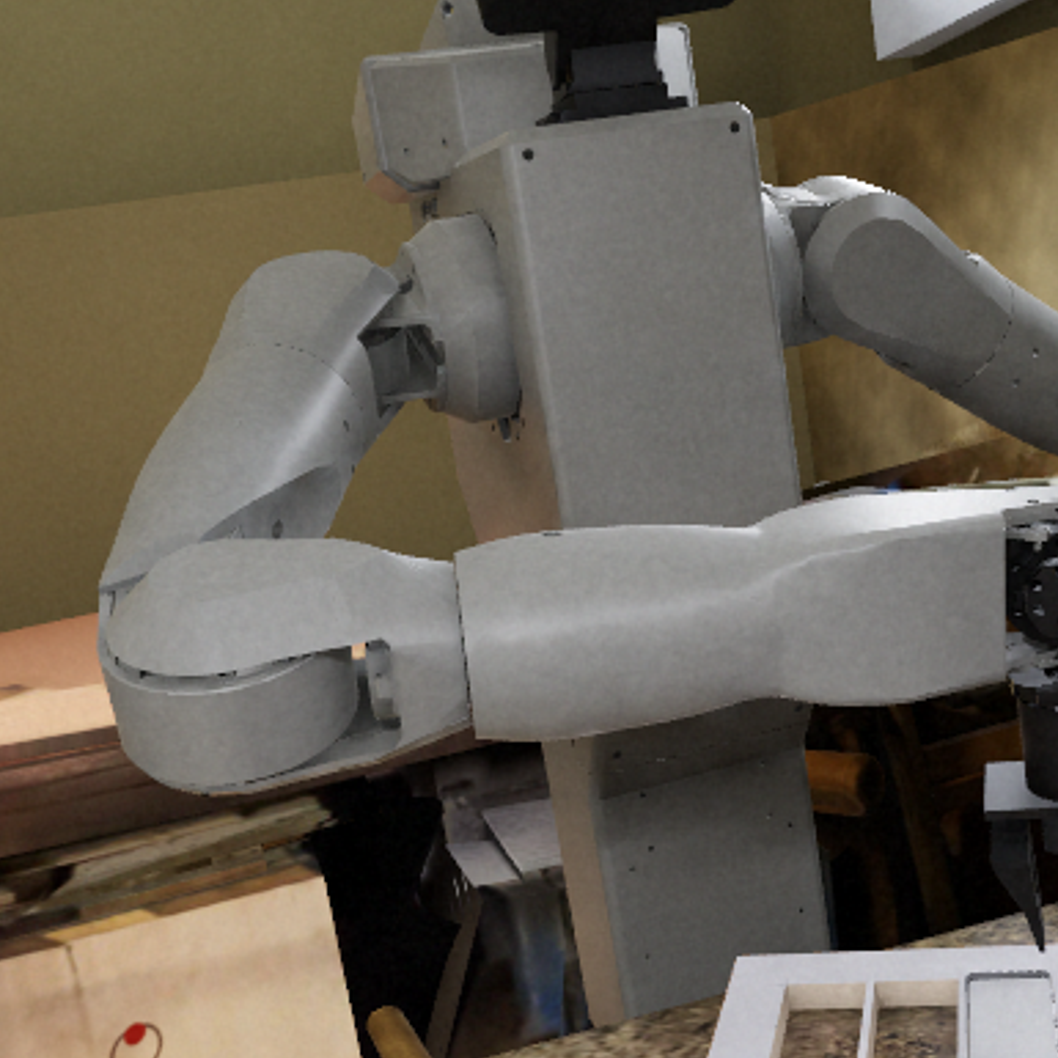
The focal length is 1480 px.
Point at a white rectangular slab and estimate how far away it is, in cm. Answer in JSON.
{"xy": [998, 1020], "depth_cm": 87.7}
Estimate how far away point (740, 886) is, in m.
1.197
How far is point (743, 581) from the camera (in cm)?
72.5
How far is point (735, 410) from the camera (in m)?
1.064
